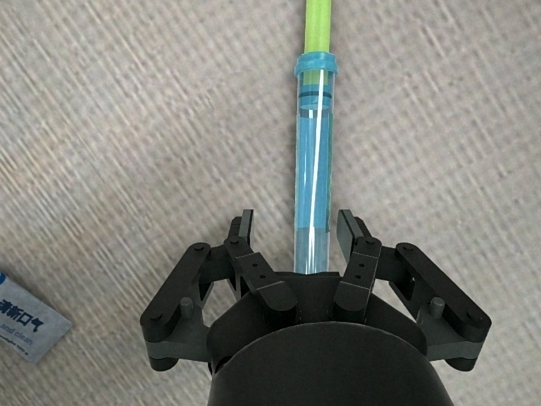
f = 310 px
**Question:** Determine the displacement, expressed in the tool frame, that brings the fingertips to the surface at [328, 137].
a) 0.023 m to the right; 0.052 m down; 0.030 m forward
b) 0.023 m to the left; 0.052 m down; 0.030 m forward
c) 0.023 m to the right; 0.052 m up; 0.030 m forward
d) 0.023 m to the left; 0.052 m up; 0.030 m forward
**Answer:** c)

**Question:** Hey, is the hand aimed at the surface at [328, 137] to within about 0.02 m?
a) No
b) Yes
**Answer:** a)

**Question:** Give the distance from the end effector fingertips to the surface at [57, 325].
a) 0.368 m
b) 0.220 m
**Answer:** b)

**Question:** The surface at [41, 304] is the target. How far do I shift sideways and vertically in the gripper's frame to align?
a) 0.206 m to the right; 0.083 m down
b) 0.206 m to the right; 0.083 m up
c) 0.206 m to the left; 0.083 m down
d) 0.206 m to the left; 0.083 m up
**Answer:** c)

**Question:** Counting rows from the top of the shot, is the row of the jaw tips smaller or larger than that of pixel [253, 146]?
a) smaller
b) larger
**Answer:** b)

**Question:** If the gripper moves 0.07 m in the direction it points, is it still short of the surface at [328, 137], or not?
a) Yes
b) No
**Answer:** b)

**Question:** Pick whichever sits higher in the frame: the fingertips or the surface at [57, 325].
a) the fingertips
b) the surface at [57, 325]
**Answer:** a)

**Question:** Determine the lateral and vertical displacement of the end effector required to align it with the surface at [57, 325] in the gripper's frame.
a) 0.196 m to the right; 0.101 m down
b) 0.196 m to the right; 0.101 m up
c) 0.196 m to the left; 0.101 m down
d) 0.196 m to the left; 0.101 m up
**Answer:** c)

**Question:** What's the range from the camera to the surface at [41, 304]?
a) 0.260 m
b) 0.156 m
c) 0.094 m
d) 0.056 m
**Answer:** a)

